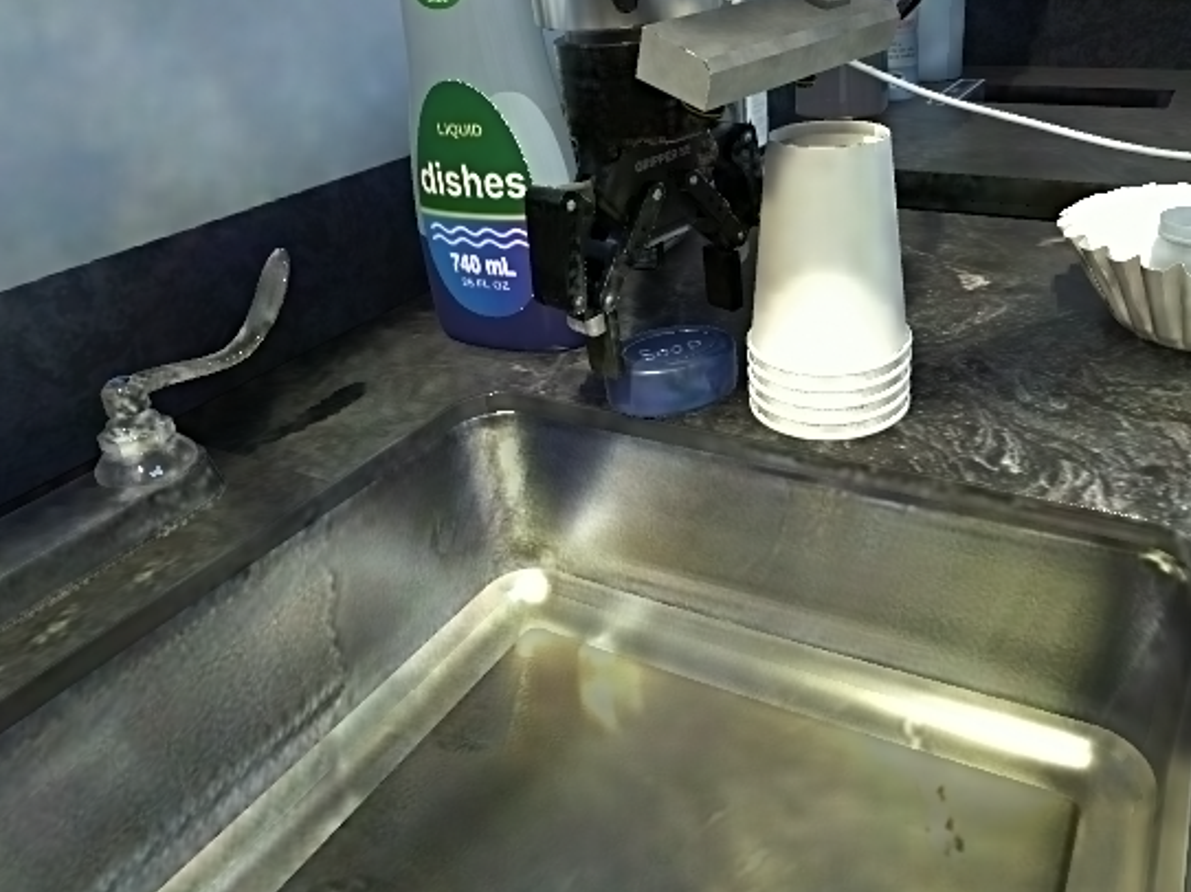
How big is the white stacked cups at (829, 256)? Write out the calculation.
Actual size ~ 12.9 cm
Edge pixels: (829, 121), (829, 375)
Size in pixels = 375 - 121 = 254 px
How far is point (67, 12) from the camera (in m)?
0.482
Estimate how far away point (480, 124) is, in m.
0.537
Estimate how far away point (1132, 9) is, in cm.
135.5
